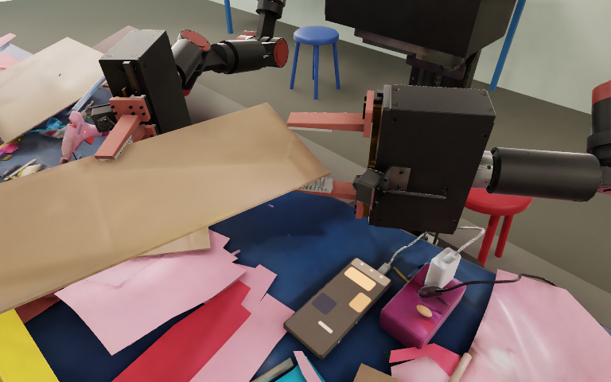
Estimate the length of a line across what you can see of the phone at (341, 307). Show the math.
True span: about 6.8 cm
Opposite edges: (321, 288), (357, 322)
Span in the image = sqrt((357 - 321)^2 + (322 - 288)^2) = 50 px
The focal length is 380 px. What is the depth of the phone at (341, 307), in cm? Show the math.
Depth = focal length * true span / span in the image = 380 * 6.8 / 50 = 51.7 cm
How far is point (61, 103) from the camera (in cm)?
86.7
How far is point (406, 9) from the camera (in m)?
0.618
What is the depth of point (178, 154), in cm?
38.3
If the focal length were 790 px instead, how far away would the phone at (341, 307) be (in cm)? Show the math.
Depth = focal length * true span / span in the image = 790 * 6.8 / 50 = 107.4 cm
